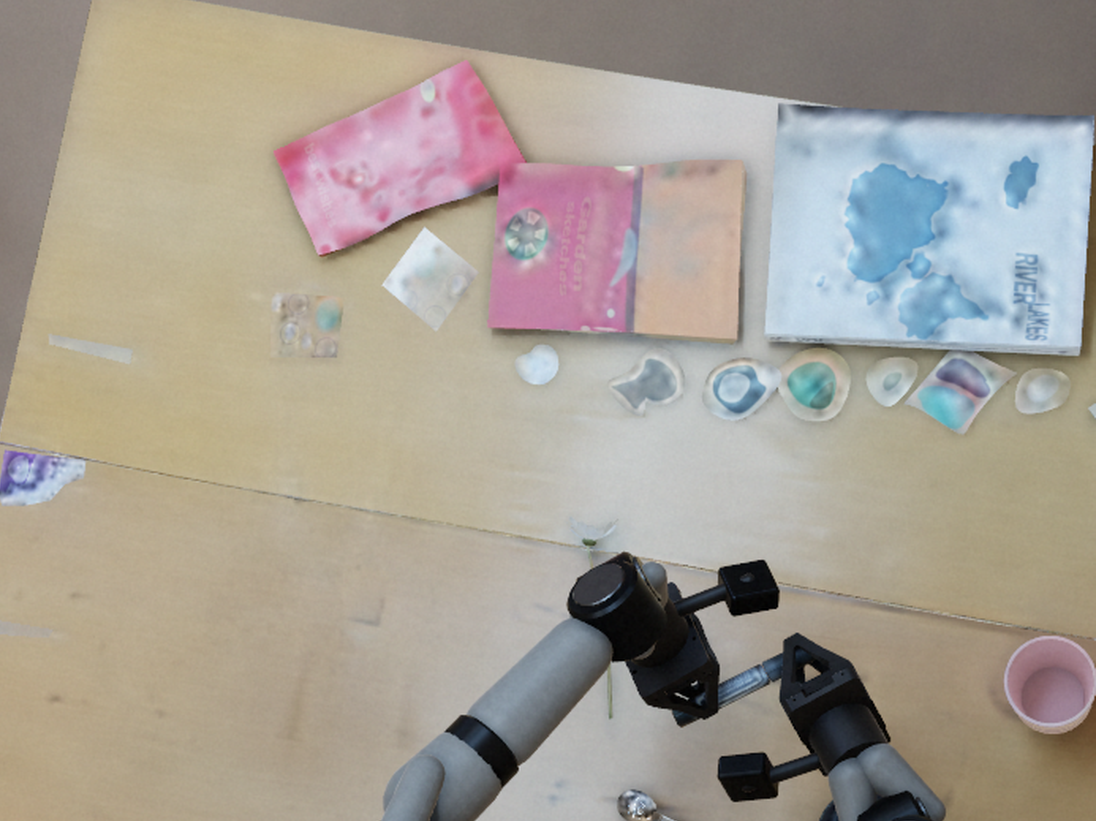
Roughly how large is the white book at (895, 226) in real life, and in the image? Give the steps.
Physical size ≈ 27.6 cm
Endpoints: (772, 220), (1088, 236)
Size in pixels = √((1088 - 772)² + (236 - 220)²) = 316 px
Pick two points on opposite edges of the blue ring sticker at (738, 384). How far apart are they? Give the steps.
Physical size ≈ 6.5 cm
Endpoints: (711, 412), (763, 360)
Size in pixels = √((763 - 711)² + (412 - 360)²) = 74 px
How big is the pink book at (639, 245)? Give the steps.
Physical size ≈ 22.2 cm
Endpoints: (495, 235), (740, 252)
Size in pixels = √((740 - 495)² + (252 - 235)²) = 246 px
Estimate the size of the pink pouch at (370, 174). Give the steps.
Physical size ≈ 20.5 cm
Endpoints: (297, 209), (499, 113)
Size in pixels = √((499 - 297)² + (209 - 113)²) = 224 px
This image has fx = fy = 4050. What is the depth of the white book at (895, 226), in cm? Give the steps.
Depth = focal length · physical size / size in pixels = 4050 · 27.6 / 316 = 353.7 cm
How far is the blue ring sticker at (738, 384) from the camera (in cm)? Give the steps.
Depth = focal length · physical size / size in pixels = 4050 · 6.5 / 74 = 355.7 cm
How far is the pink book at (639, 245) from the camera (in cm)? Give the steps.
Depth = focal length · physical size / size in pixels = 4050 · 22.2 / 246 = 365.5 cm
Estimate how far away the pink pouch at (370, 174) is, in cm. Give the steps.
Depth = focal length · physical size / size in pixels = 4050 · 20.5 / 224 = 370.6 cm
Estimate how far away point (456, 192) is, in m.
3.695
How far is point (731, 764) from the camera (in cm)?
336.6
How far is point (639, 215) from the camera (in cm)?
364.8
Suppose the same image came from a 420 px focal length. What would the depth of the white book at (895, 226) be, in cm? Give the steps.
Depth = focal length · physical size / size in pixels = 420 · 27.6 / 316 = 36.7 cm
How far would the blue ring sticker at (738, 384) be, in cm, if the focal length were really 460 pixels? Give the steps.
Depth = focal length · physical size / size in pixels = 460 · 6.5 / 74 = 40.4 cm
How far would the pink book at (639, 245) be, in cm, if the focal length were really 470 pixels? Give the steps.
Depth = focal length · physical size / size in pixels = 470 · 22.2 / 246 = 42.4 cm
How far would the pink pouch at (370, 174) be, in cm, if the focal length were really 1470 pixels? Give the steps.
Depth = focal length · physical size / size in pixels = 1470 · 20.5 / 224 = 134.5 cm
